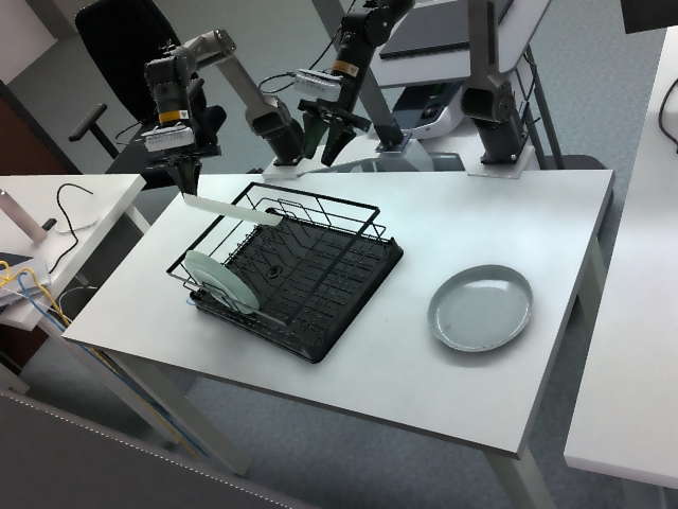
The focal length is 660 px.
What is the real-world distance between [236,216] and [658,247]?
699mm

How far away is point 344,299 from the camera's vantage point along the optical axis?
1.287m

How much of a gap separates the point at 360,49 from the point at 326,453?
52.21 inches

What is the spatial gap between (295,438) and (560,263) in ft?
4.006

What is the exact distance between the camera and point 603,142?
2.437 meters

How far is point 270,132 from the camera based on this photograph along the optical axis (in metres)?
1.671

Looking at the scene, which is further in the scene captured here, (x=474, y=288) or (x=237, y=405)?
(x=237, y=405)

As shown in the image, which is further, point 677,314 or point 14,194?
point 14,194

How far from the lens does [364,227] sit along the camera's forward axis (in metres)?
1.234

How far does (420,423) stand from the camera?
3.394 feet

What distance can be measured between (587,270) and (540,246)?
0.710ft

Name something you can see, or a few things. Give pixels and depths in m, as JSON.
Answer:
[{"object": "pinkish-brown flask", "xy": [25, 226], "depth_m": 2.022}, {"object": "black dish rack", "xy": [346, 249], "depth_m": 1.214}, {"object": "pale green plate", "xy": [208, 265], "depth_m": 1.263}, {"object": "grey plate", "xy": [491, 312], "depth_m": 1.124}, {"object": "white plate", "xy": [230, 212], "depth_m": 1.120}]

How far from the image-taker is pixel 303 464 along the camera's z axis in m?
2.002

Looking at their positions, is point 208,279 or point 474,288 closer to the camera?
point 474,288

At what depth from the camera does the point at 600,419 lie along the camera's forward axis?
3.001ft

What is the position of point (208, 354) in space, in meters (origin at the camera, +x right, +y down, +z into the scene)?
(-0.271, 0.207, 1.364)

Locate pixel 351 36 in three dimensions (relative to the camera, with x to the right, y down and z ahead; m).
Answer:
(0.020, -0.349, 1.056)

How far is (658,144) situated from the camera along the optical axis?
4.052 ft
